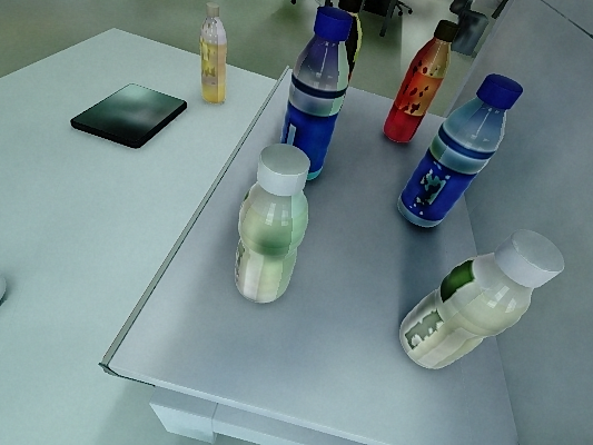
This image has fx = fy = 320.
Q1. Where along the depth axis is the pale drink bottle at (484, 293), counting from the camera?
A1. 24.3 centimetres

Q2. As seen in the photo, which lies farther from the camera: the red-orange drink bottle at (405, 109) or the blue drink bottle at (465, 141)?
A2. the red-orange drink bottle

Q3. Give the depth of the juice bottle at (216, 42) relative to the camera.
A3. 78.4 centimetres

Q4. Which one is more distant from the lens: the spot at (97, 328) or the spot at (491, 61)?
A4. the spot at (491, 61)

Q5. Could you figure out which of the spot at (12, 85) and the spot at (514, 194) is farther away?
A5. the spot at (12, 85)

